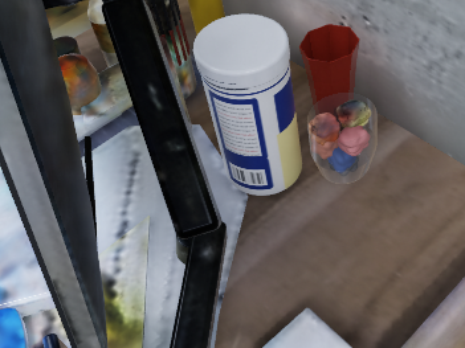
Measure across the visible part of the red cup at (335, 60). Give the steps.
Real size ≈ 7.1 cm
Edges: (304, 68), (357, 55)
Size in the image = √((357 − 304)² + (68 − 55)²) = 55 px
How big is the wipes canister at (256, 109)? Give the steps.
Real size ≈ 24.2 cm
Edges: (233, 14), (277, 193)
Size in the image = √((277 − 233)² + (193 − 14)²) = 184 px
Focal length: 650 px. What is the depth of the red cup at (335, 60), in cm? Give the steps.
Depth = focal length × real size / size in the image = 650 × 7.1 / 55 = 83.9 cm
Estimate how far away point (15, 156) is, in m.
0.436
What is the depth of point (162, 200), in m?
0.877
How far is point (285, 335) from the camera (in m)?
0.667
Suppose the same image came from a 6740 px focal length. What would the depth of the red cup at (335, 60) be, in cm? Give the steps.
Depth = focal length × real size / size in the image = 6740 × 7.1 / 55 = 870.1 cm
